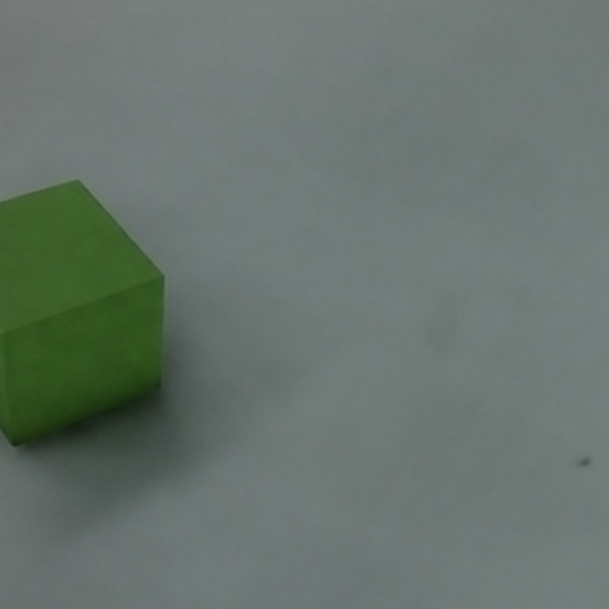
<question>which one closer to camera, the surface at (374,291) or the green block seen at (64,329)?</question>
<answer>It's the green block seen at (64,329).</answer>
<question>Camera-to-surface at (144,472) range?</question>
<answer>It's about 0.251 meters away.</answer>
<question>Please report the distance between the lens and the surface at (209,247).</question>
<answer>I'd say 0.304 meters.</answer>
<question>Is the camera closer to the surface at (38,590) than to the surface at (250,385)?</question>
<answer>Yes</answer>
<question>Measure the straight-line distance from the surface at (209,247) to the surface at (369,299).</question>
<answer>Estimated: 0.041 meters.</answer>
<question>Which is at a greater distance from the camera, the surface at (494,151) or the surface at (369,299)?</question>
<answer>The surface at (494,151) is more distant.</answer>
